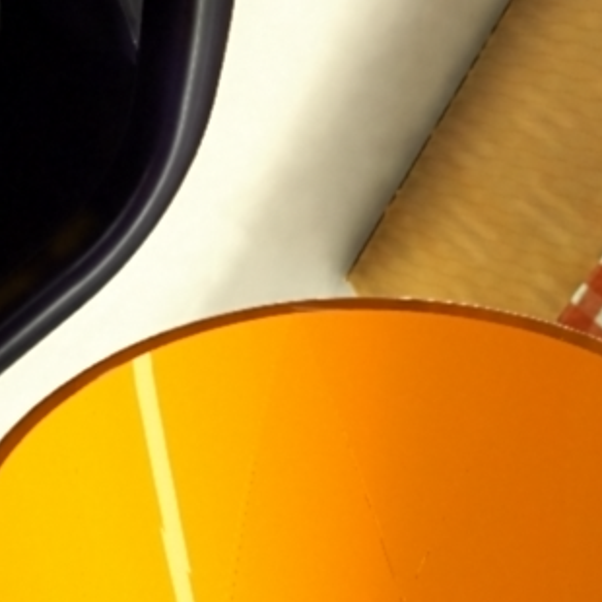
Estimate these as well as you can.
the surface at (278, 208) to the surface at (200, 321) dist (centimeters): 11.4
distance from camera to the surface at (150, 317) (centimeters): 22.3
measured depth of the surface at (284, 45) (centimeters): 19.9
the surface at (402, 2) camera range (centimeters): 22.1
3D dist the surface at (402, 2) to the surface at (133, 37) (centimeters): 10.5
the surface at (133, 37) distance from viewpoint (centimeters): 12.8
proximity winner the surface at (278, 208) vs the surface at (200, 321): surface at (200, 321)
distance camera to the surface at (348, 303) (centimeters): 12.8
